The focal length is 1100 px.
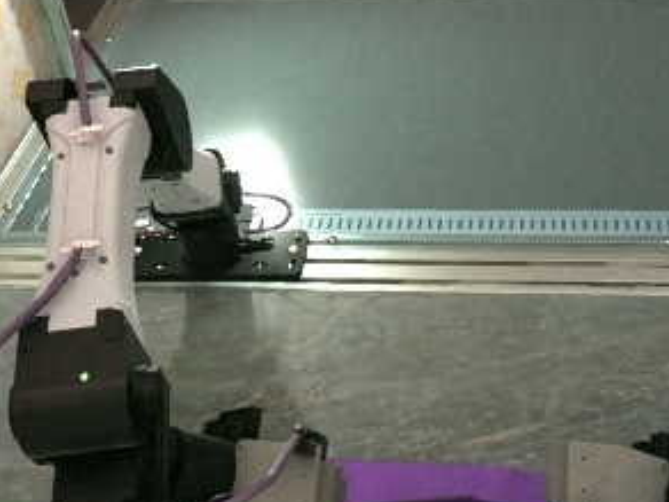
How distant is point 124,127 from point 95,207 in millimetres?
68

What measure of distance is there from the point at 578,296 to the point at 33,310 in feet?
1.96

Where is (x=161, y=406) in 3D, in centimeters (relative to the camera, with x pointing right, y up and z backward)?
(-10.0, -9.0, -65.9)

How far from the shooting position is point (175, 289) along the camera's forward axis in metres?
1.18

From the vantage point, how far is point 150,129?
2.701 feet

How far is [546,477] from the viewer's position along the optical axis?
711 mm

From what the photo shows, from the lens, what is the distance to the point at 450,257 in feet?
3.83

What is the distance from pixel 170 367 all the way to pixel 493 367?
31.4cm

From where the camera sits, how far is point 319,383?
105.6 cm

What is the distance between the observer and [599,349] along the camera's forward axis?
104.1 centimetres

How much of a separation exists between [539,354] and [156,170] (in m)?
0.42

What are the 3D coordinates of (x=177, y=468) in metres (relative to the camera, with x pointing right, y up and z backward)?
(-0.102, -0.141, -0.739)

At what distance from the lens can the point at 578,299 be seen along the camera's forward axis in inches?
43.02

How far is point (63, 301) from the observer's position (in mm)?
681

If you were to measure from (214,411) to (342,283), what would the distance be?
0.20 metres

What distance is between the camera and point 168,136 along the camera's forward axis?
0.81 meters

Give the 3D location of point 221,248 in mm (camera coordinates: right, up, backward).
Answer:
(-118, 3, -1161)
